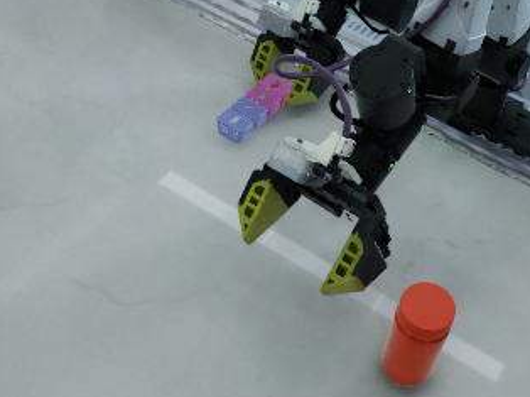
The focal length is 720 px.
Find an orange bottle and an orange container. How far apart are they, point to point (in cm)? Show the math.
Orange bottle: at (411, 353), depth ≈ 66.0 cm
Orange container: at (422, 303), depth ≈ 64.4 cm
Offset in the image plane ≈ 4.9 cm
Depth offset = 66.0 - 64.4 = 1.6 cm
Distance = √(offset in the image plane² + depth offset²) = √(4.9² + 1.6²) = 5.2 cm
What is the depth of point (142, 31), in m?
0.999
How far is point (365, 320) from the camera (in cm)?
75.6
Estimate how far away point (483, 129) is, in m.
0.932
